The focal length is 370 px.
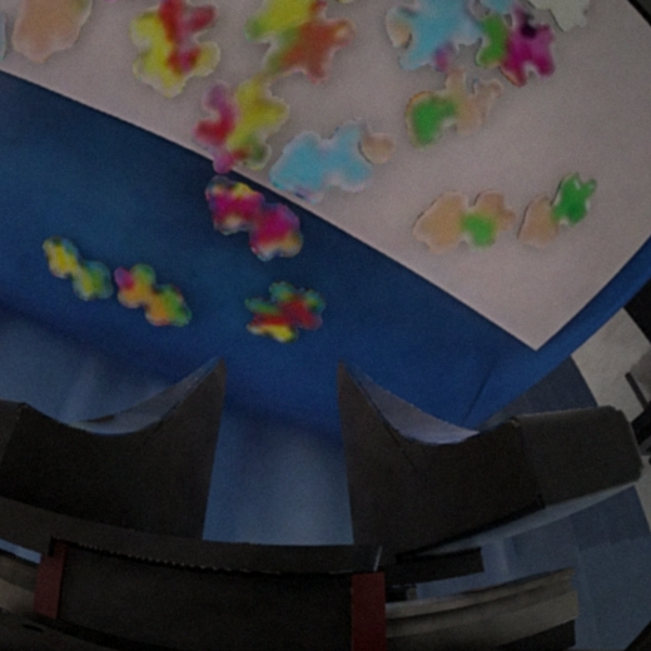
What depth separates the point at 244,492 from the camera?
20.6cm

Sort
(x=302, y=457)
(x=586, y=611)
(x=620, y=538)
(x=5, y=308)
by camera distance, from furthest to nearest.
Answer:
(x=620, y=538) → (x=586, y=611) → (x=302, y=457) → (x=5, y=308)

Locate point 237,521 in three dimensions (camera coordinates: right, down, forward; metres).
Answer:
(-0.048, 0.112, 0.186)

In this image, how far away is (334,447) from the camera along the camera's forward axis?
0.928ft

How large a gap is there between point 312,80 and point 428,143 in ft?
0.14

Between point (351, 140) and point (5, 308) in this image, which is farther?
point (5, 308)

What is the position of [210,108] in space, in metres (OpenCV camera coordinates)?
(-0.036, -0.072, 0.103)

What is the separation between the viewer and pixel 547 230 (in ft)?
0.44

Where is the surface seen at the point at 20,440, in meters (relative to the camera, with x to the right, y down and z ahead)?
(-0.034, 0.013, 0.030)

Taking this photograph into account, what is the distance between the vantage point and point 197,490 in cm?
10.3

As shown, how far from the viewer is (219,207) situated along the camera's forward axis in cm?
12.7

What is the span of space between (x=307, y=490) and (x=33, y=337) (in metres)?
0.21

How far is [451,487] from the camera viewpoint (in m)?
0.05

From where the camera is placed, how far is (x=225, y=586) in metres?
0.02

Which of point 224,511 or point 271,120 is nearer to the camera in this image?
point 271,120

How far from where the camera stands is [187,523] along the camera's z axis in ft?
0.30

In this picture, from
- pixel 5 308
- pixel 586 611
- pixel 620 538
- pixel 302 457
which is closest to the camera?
pixel 5 308

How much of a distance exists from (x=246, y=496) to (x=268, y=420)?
0.07 meters

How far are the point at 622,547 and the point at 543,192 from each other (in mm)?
765

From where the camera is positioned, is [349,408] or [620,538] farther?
[620,538]

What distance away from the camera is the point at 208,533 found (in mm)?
166

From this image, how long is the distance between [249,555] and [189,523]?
0.09m

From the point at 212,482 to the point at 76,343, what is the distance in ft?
0.41
